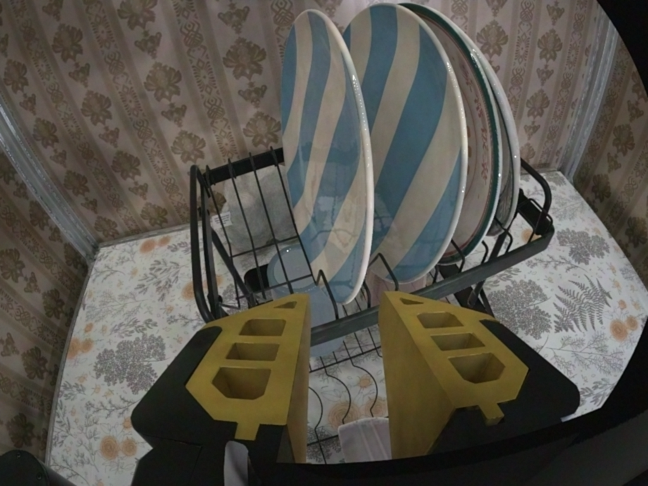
How far off is the spot at pixel <567, 37> from whoever took this picture? Report lengths in cm. Answer in a sentence.
The camera is separated from the spot at pixel <567, 37> by 41.7 cm.

Is the spot at pixel <509, 209> set back farther from the camera than the spot at pixel <382, 188>? (Y/N)
N

Between the spot at pixel <343, 331> and the spot at pixel <590, 7>, what's closest to the camera? Answer in a sentence.
Between the spot at pixel <343, 331> and the spot at pixel <590, 7>, the one closer to the camera is the spot at pixel <343, 331>.

Distance, the spot at pixel <590, 7> to the black dish rack at <330, 332>? Report lengths in cm. Answer in a sentence.
From the spot at pixel <590, 7> to the black dish rack at <330, 332> it is 74.7 cm.

Can you tell how far the black dish rack at <330, 332> is from the camera? Report lengths in cm. Answer in a sentence.
The range from the camera to the black dish rack at <330, 332> is 19.0 cm.

camera to the spot at pixel <406, 61> distance pls
Report lengths in cm. Answer in a sentence.
The z-distance from the camera to the spot at pixel <406, 61> is 17.2 cm.

Is the spot at pixel <263, 180> in excess of 30 cm from the lens? (Y/N)
Y

